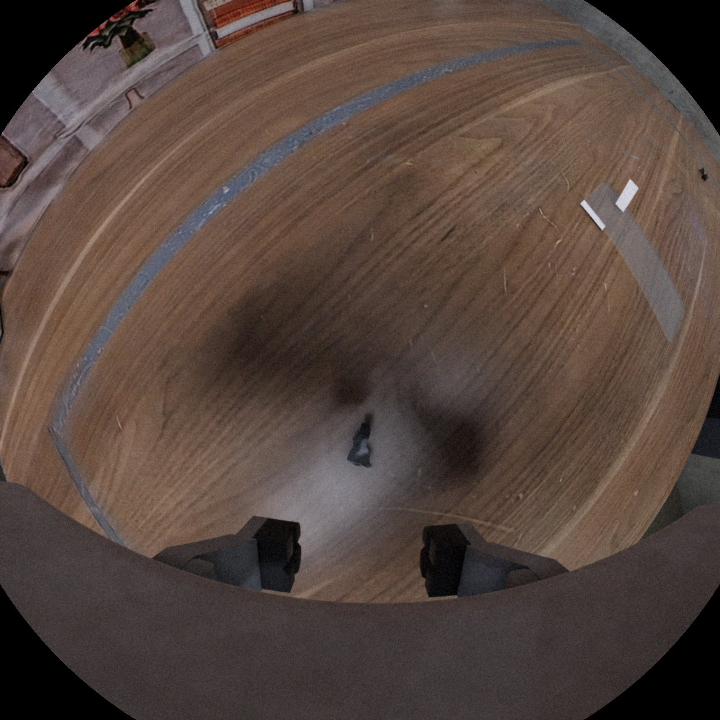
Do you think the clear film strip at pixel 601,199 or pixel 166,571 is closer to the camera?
pixel 166,571
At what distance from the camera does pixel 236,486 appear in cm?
16.0 centimeters
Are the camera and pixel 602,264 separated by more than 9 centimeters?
yes
